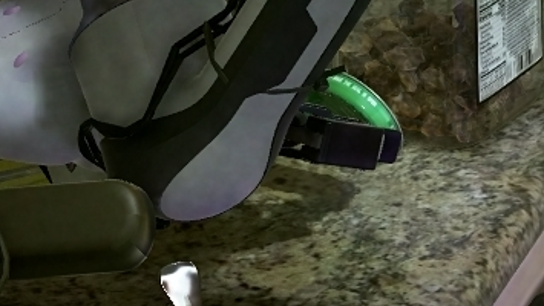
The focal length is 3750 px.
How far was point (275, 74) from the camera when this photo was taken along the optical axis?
80.80 inches

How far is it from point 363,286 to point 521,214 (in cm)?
14.4

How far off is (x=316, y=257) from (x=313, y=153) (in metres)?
0.097

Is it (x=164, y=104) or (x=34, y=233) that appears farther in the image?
(x=164, y=104)

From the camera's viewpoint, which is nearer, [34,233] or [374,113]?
[34,233]

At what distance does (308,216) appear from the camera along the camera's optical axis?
242.3 centimetres

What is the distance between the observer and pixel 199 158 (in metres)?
2.085

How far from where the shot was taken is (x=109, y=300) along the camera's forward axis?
2327 millimetres

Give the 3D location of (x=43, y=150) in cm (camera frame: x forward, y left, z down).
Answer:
(218.5, 13.3, -0.1)

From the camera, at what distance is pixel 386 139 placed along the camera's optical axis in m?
2.377

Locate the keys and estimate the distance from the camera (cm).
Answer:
(181, 283), 228.1 cm

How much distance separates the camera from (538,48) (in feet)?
8.361

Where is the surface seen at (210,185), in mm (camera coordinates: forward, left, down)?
(2100, 34, 18)

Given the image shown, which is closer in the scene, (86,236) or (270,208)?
(86,236)

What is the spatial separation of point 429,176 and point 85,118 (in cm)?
35.8

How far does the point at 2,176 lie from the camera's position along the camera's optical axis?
2.449 meters

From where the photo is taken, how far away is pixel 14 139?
216.5 cm

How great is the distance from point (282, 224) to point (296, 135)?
0.120m
